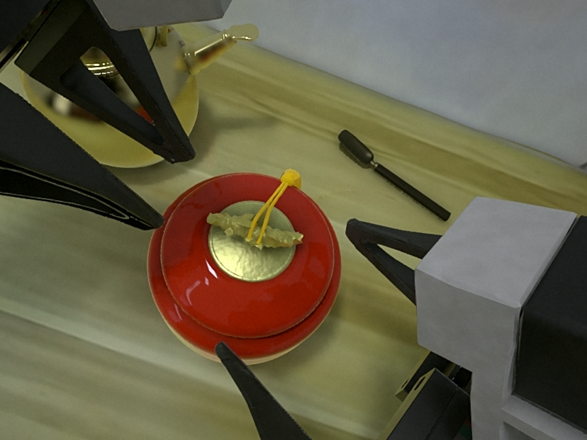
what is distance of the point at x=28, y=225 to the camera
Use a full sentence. From where the picture was taken, the point at x=28, y=225 is about 27.7 cm away.
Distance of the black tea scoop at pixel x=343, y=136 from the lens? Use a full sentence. The distance from the camera to the black tea scoop at pixel x=343, y=136 is 36.6 cm.
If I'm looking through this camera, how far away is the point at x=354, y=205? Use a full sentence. Seen from the camera, the point at x=354, y=205 lies at a depth of 34.8 cm.
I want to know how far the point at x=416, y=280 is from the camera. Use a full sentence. The point at x=416, y=280 is at a depth of 7.2 cm.
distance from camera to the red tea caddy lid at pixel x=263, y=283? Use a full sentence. The red tea caddy lid at pixel x=263, y=283 lies at roughly 17.7 cm from the camera.
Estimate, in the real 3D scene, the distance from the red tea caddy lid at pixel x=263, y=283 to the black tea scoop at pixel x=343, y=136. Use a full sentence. The distance separating the red tea caddy lid at pixel x=263, y=283 and the black tea scoop at pixel x=343, y=136 is roughly 23.6 cm.
